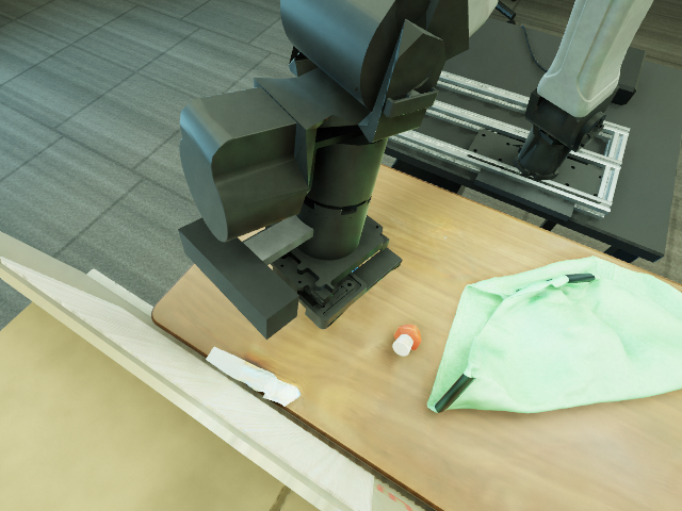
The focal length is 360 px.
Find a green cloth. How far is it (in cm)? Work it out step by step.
Location: (642, 318)
Edges: (543, 267), (562, 408)
Size in the image = sqrt((562 - 543)**2 + (408 - 267)**2) = 142 px
Physical size ~ 14.9 cm
Depth = focal length * physical size / size in the image = 360 * 14.9 / 142 = 37.8 cm
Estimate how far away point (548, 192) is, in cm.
52.3
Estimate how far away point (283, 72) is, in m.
1.86
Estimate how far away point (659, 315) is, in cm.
38.2
